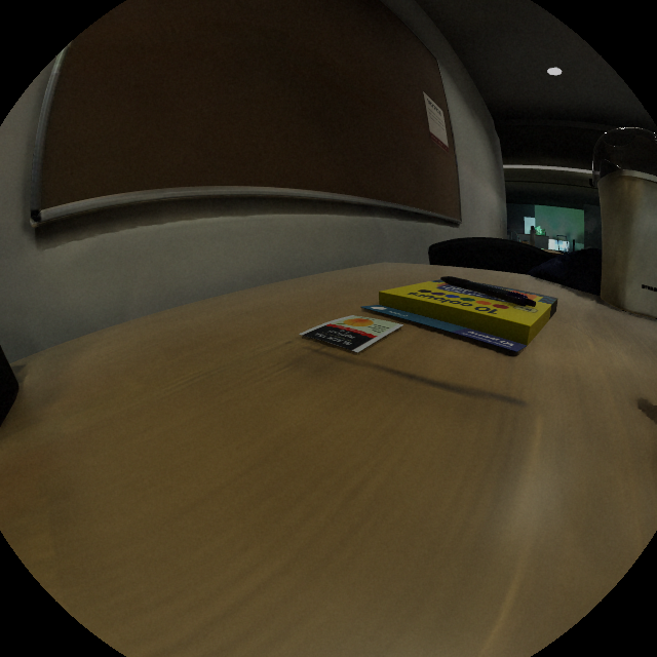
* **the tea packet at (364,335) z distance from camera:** 190mm.
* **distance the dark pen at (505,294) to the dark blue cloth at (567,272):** 328mm.
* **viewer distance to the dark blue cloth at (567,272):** 350mm.
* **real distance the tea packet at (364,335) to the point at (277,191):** 418mm.
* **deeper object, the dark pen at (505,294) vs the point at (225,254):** The point at (225,254).
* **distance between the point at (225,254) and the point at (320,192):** 271mm.
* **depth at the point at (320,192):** 560mm.
